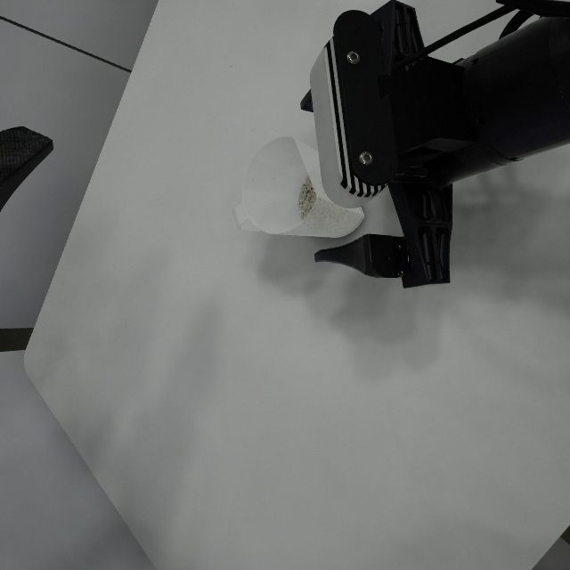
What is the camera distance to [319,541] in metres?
0.456

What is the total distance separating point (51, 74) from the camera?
2.104ft

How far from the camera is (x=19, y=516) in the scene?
559 millimetres

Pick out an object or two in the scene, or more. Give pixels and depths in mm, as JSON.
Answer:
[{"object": "translucent plastic measuring cup", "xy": [269, 189], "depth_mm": 435}]

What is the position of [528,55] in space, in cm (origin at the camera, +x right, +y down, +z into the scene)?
(10.2, -9.6, 22.9)

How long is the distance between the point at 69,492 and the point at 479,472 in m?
0.455

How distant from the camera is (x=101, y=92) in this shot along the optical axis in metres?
0.695

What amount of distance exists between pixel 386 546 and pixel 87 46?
62.4 cm

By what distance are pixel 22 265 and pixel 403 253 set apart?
0.622m

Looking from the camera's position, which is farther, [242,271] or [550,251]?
[242,271]

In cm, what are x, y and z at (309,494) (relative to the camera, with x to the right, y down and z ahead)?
(2.1, 17.8, 46.4)

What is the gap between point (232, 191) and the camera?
0.530 meters

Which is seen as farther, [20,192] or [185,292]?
[20,192]

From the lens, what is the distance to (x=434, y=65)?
0.246 meters

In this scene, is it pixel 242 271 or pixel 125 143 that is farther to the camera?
pixel 125 143

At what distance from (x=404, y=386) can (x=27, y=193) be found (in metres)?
0.548

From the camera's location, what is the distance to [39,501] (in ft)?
1.915

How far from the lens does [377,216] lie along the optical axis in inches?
17.09
